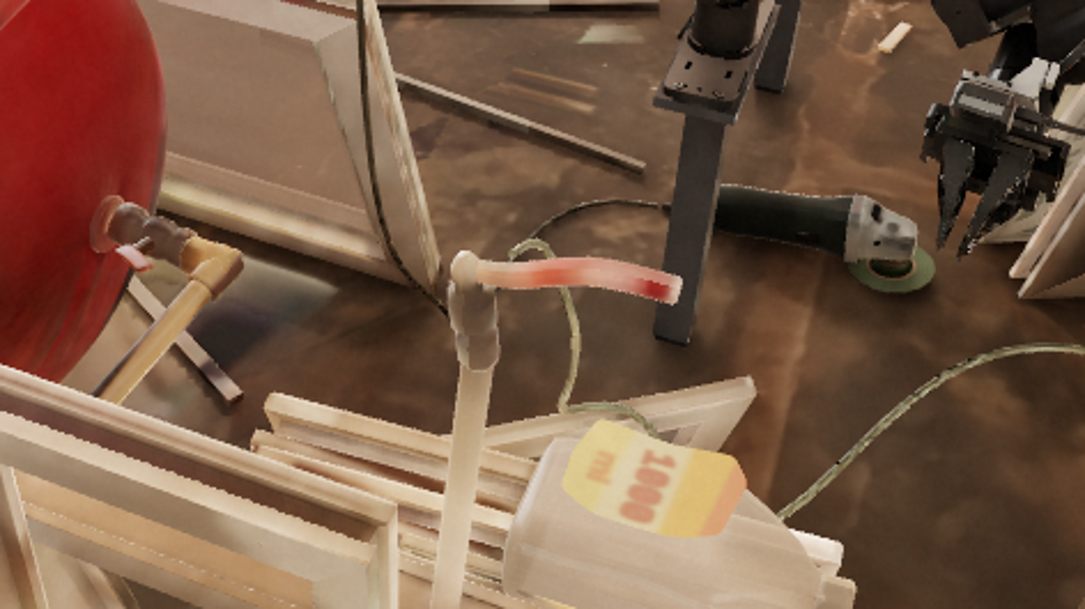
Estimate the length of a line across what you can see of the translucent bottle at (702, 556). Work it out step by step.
Real size ≈ 18.1 cm
Endpoints: (524, 496), (825, 598)
Size in pixels = √((825 − 524)² + (598 − 496)²) = 318 px
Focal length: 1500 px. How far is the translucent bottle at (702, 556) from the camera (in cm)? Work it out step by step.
Depth = focal length × real size ÷ size in pixels = 1500 × 18.1 ÷ 318 = 85.4 cm
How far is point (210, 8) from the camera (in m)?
1.46
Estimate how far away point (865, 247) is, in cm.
180.8
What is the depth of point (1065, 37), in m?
1.11
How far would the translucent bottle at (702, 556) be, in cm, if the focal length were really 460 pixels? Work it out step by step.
Depth = focal length × real size ÷ size in pixels = 460 × 18.1 ÷ 318 = 26.2 cm
